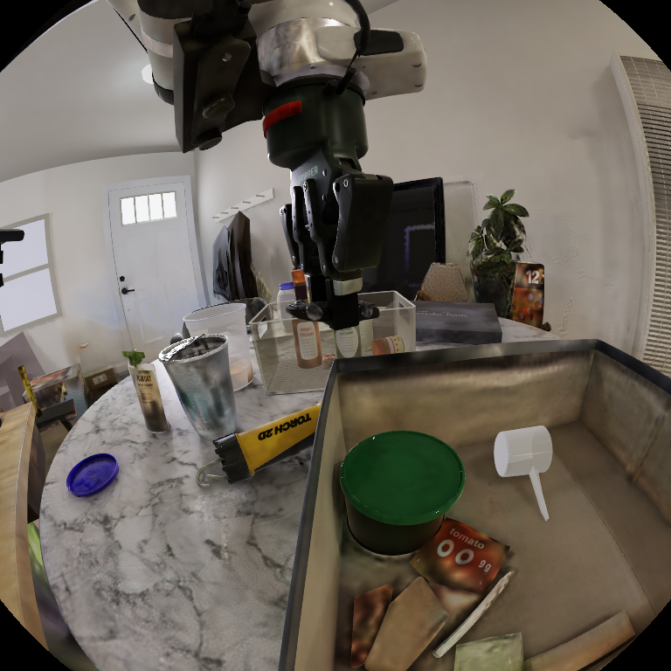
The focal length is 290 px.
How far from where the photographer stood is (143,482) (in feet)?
0.878

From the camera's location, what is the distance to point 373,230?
160mm

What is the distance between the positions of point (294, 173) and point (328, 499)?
0.234 metres

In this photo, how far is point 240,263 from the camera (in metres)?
2.003

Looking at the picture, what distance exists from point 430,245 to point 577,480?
1056 millimetres

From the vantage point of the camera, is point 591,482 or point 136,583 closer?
point 136,583

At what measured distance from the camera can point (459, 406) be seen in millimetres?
279

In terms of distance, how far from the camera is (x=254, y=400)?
1.491 feet

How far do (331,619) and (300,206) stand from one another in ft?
0.910

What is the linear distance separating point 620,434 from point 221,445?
425mm

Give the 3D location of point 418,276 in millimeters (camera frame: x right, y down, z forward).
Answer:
(348, -246, 1178)

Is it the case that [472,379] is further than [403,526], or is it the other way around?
[472,379]

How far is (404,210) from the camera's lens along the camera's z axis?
3.789 ft

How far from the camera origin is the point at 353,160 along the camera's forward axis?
16.0 centimetres

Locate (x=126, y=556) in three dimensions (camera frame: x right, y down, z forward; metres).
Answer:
(-0.193, 0.204, 0.167)

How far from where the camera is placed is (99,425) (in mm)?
382

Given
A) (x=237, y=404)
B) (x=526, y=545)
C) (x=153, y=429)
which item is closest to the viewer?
(x=526, y=545)

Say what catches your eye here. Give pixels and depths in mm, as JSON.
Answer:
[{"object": "thin white stick", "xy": [469, 622], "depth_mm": 107}, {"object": "potted plant", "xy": [490, 266], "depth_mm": 827}, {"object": "green round lid", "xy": [389, 482], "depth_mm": 177}, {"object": "grey tumbler", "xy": [209, 374], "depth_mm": 322}]
